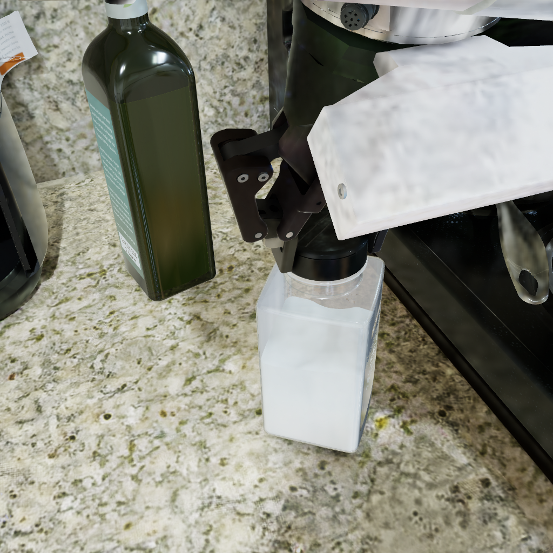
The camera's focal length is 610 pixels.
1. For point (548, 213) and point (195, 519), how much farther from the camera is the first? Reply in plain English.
Estimated 18.3 centimeters.
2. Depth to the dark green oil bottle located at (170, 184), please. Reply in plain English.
That's 51.6 centimeters.
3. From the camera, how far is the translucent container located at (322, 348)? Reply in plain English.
The translucent container located at (322, 348) sits about 38.4 centimeters away.
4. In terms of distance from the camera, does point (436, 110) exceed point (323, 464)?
no
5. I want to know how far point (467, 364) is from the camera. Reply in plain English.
Approximately 50.2 centimeters.
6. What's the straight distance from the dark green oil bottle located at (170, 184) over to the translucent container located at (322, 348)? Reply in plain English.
Close to 21.5 centimeters.
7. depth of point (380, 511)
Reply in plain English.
41.5 centimeters or so.
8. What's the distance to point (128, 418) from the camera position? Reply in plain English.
It's about 47.8 centimeters away.
